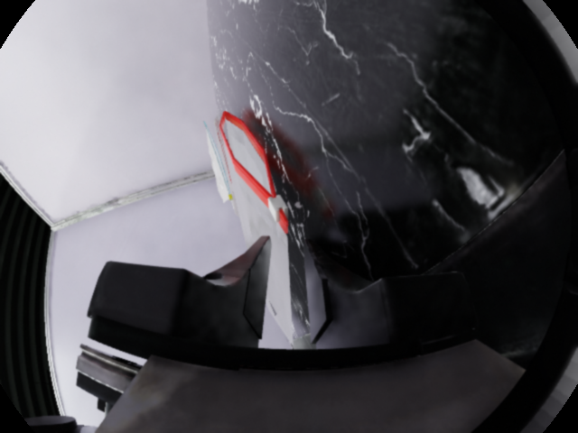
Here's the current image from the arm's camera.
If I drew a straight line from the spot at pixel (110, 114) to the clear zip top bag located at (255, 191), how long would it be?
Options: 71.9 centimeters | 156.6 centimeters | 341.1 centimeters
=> 71.9 centimeters
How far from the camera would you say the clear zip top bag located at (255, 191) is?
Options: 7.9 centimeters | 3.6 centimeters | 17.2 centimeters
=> 17.2 centimeters
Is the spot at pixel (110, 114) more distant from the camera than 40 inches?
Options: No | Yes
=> No
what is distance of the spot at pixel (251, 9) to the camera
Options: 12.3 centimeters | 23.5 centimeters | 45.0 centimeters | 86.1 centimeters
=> 12.3 centimeters
